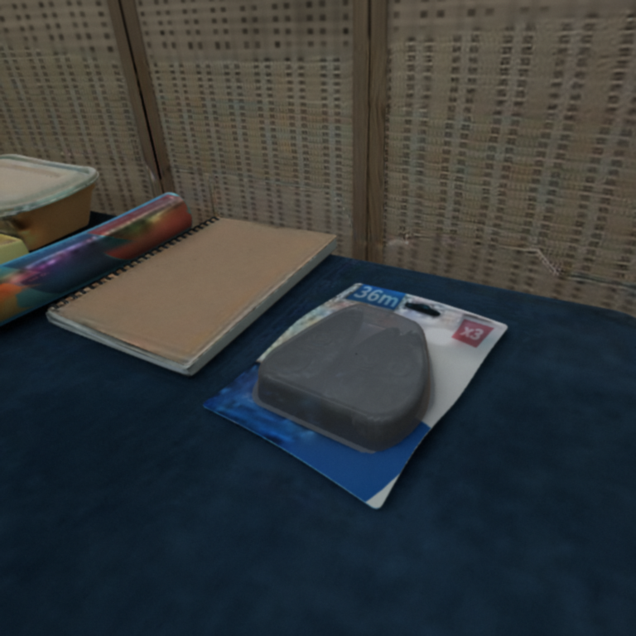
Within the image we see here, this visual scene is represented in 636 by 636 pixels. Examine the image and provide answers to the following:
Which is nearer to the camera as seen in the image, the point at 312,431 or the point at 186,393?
the point at 312,431

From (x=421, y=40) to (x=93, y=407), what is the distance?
1.977ft

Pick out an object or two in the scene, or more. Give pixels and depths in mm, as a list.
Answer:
- beige spiral notebook (168, 317): 356 mm
- colourful cylinder (26, 282): 369 mm

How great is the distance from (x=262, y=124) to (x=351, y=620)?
808 millimetres

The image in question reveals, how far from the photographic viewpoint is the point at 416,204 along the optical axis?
748 millimetres

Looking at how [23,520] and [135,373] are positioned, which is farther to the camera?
[135,373]

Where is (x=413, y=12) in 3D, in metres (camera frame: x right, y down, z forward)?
(0.124, -0.396, 0.620)

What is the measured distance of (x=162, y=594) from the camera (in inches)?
7.97

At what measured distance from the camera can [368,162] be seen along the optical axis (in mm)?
767

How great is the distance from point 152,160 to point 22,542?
3.047 feet

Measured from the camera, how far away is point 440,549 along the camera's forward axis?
8.34 inches

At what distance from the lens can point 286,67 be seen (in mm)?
770

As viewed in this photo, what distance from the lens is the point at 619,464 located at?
0.243 m

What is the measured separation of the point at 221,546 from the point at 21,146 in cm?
117.4

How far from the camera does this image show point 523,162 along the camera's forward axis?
2.066ft

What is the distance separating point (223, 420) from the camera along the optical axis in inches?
11.16

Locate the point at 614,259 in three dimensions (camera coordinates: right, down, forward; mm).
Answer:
(384, -76, 621)

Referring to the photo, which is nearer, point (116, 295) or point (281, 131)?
point (116, 295)
